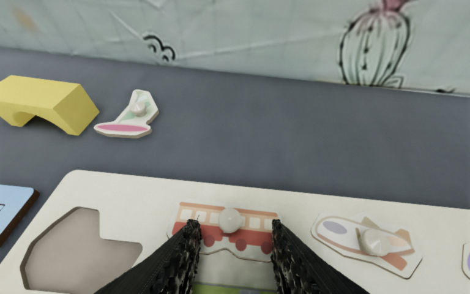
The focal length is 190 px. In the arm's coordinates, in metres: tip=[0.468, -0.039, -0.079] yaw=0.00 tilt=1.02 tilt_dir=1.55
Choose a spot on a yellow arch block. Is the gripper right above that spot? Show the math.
Yellow arch block: pixel (66, 97)
Spot straight below the gripper: (234, 235)
Gap right in the image ≈ -0.120 m
Gap up in the image ≈ 0.084 m
Image right, in the arm's axes = (cos(yaw), sin(yaw)) = (cos(0.00), sin(0.00)) = (1.000, 0.000)
Image up, in the arm's axes = (-sin(yaw), cos(yaw)) = (0.000, 1.000)
Move = gap right × image right + gap up × image up = -0.120 × (1.000, 0.000) + 0.084 × (0.000, 1.000) = (-0.120, 0.084) m
Target = tip + move = (0.468, -0.039) + (-0.120, 0.084) = (0.348, 0.045) m
Length of the move = √((-0.120)² + 0.084²) = 0.146 m
Lined up (within 0.02 m)? 0.146 ≥ 0.02, so no
